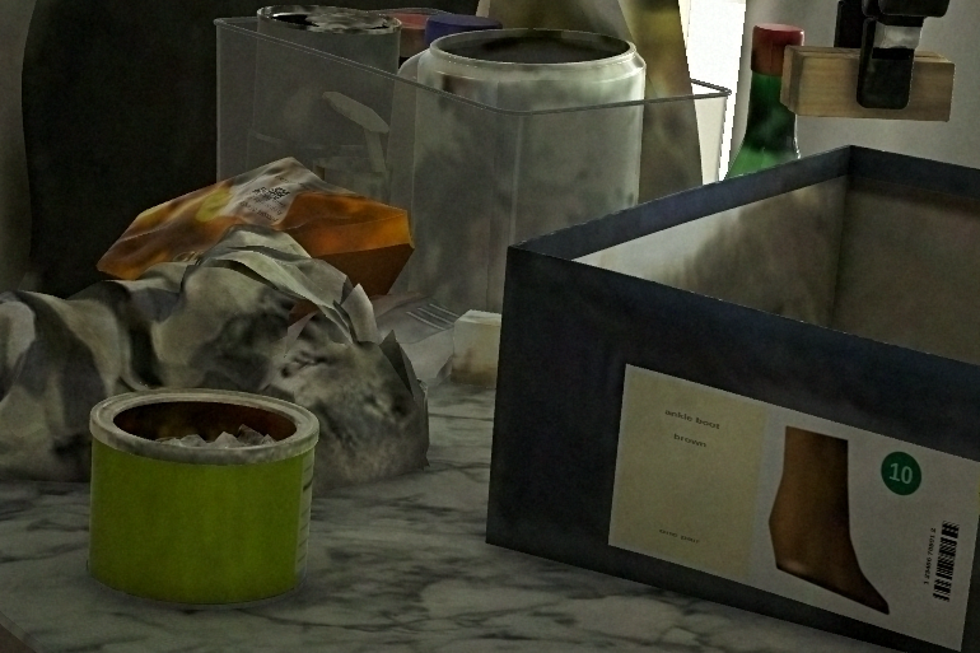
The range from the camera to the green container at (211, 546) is 1.2 metres.
